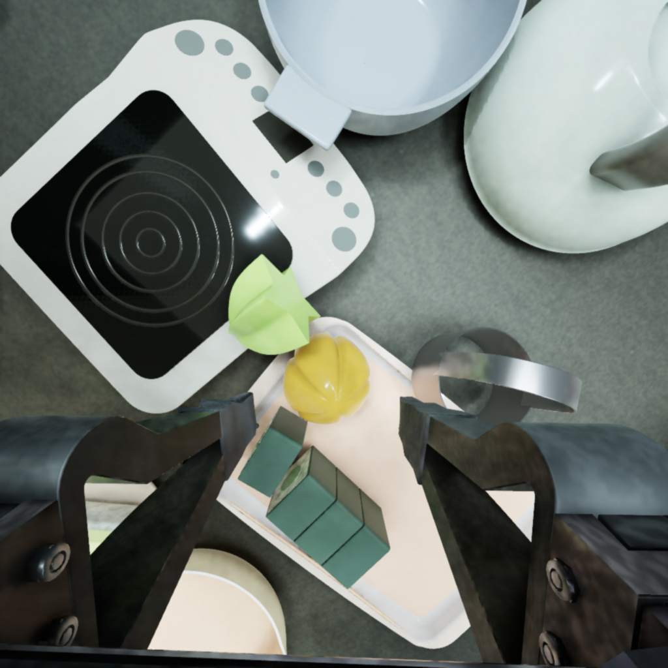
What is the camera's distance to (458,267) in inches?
7.64

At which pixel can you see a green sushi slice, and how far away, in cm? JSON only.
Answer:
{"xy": [303, 494], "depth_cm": 16.9}

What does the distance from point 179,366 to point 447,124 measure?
21.5cm

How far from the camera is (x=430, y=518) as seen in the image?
20.9 cm

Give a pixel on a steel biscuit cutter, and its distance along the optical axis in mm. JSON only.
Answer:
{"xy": [519, 384], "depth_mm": 121}

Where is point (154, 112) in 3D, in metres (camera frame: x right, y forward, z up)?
(-0.091, 0.152, 0.112)

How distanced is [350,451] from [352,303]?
0.329ft

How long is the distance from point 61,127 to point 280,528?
24.3cm

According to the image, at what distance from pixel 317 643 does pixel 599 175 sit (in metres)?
0.338

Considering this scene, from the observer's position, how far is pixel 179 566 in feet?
0.241

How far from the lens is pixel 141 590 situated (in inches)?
2.52

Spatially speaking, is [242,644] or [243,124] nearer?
[243,124]

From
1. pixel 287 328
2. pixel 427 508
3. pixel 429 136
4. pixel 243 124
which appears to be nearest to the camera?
pixel 287 328

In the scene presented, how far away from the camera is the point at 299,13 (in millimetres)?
166

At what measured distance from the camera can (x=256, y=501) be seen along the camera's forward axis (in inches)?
8.18

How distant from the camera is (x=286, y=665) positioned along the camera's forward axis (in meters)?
0.029

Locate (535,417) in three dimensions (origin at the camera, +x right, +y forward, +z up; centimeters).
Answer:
(13.7, 20.5, -5.7)

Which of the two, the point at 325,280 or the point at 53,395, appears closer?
the point at 325,280

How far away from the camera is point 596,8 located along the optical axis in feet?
0.403
